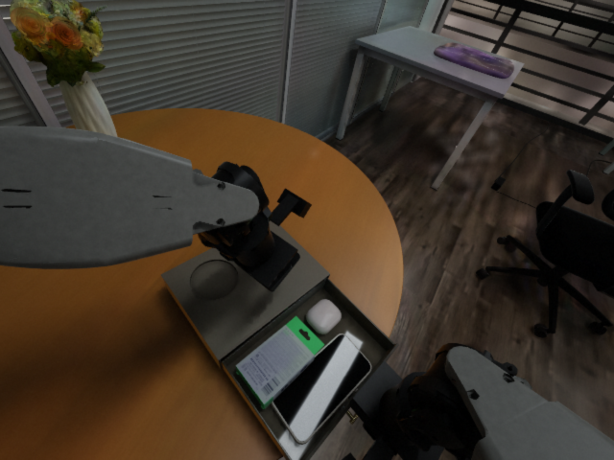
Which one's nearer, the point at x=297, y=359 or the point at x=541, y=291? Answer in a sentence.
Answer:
Checking the point at x=297, y=359 against the point at x=541, y=291, the one with less depth is the point at x=297, y=359.
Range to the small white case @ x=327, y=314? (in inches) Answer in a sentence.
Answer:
The small white case @ x=327, y=314 is at a depth of 19.4 inches.
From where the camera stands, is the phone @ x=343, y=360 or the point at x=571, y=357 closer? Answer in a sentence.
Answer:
Between the phone @ x=343, y=360 and the point at x=571, y=357, the one that comes first in depth is the phone @ x=343, y=360.
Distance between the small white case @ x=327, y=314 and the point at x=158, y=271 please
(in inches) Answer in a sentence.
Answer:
The vector from the small white case @ x=327, y=314 to the point at x=158, y=271 has a length of 13.1 inches.
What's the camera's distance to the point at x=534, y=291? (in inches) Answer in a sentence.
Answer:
The point at x=534, y=291 is at a depth of 63.6 inches.
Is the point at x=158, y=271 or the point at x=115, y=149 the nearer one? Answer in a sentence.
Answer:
In the depth comparison of the point at x=158, y=271 and the point at x=115, y=149, the closer one is the point at x=115, y=149.
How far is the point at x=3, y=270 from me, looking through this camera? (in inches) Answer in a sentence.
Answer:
The estimated depth of the point at x=3, y=270 from the camera is 18.8 inches.
